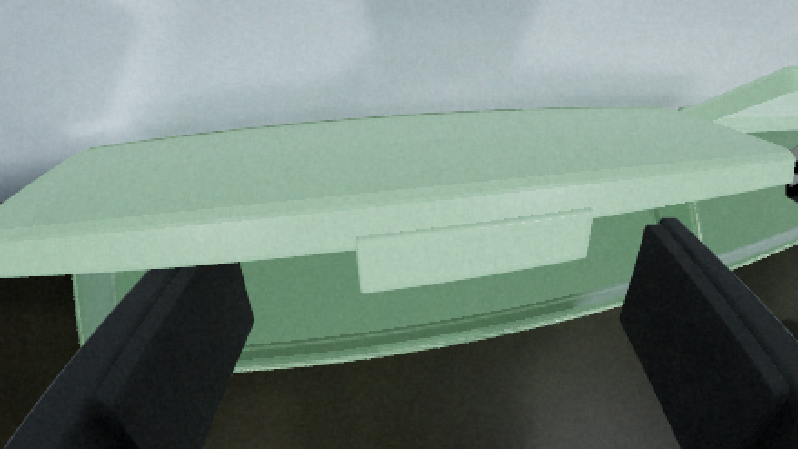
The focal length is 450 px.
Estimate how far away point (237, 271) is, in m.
0.074
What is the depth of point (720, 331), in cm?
4.8
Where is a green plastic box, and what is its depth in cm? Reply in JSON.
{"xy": [428, 259], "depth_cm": 6.4}
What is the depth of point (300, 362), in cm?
9.8
